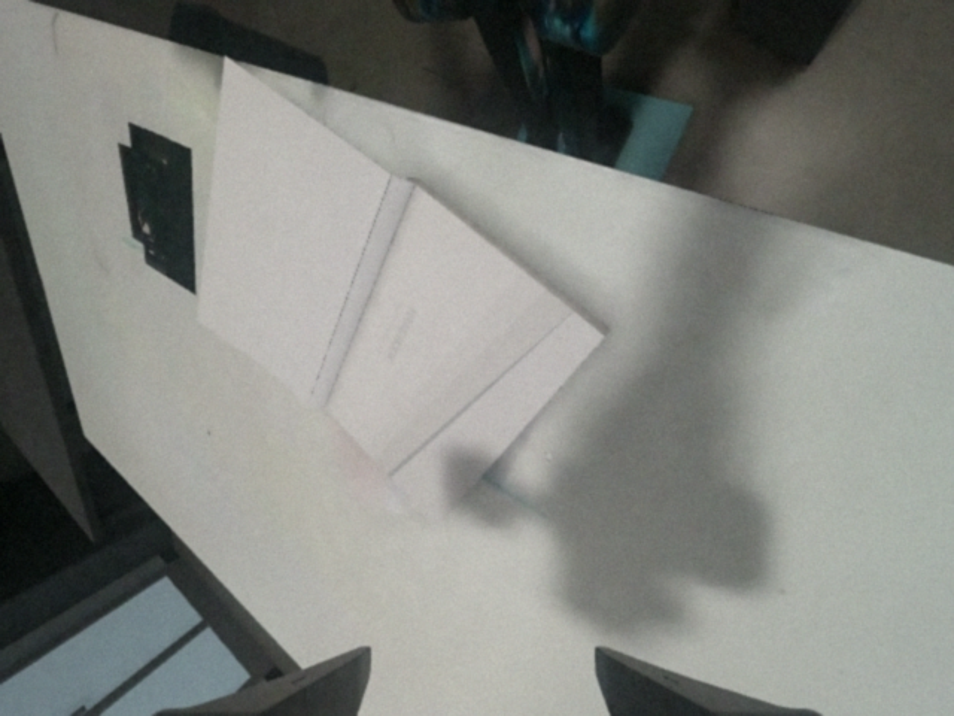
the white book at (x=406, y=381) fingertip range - 7 inches.
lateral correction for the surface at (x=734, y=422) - Right.
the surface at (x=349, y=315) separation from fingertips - 9 inches.
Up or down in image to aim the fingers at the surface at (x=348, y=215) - Up.
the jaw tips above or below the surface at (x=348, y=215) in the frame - Below.
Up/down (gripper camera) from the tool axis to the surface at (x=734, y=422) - Up.
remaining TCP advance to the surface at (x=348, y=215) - 3 inches.
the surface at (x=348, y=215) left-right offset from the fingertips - Left 3 inches.
